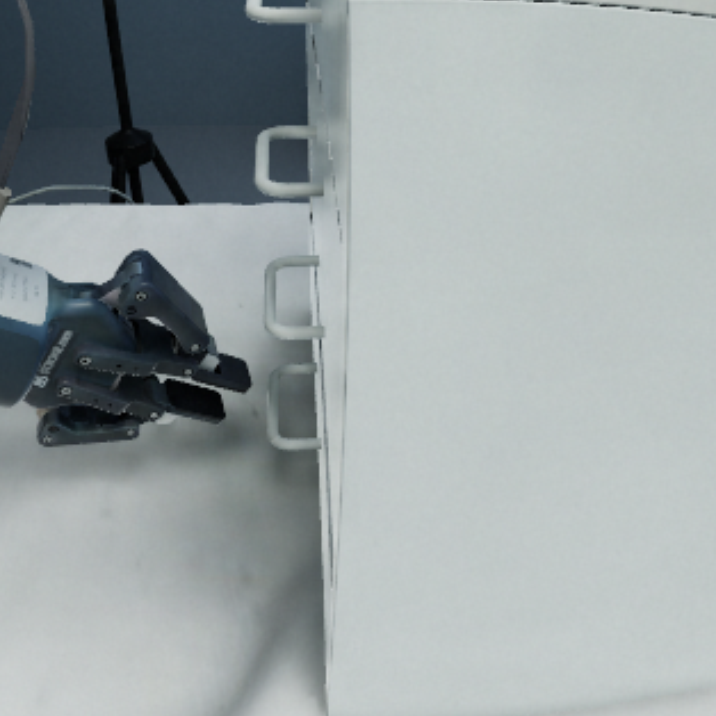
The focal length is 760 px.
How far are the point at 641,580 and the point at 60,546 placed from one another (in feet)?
1.060

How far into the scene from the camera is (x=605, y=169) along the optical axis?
165mm

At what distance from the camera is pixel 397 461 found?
0.221 m

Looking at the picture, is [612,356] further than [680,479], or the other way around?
[680,479]

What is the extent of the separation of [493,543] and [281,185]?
170mm

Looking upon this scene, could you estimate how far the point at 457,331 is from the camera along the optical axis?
0.191m

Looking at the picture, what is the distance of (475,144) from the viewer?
159mm

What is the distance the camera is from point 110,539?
427 millimetres

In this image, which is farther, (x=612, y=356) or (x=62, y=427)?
(x=62, y=427)

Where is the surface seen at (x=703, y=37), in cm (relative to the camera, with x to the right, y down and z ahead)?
(7.8, -6.8, 14.6)

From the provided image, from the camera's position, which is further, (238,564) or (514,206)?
(238,564)

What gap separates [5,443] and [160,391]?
0.151 metres

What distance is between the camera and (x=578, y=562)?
0.865 ft

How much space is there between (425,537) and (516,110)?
144mm

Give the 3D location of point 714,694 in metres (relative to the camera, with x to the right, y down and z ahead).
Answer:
(0.201, 0.181, 0.359)

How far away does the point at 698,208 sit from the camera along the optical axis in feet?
0.569

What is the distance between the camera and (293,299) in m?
0.620
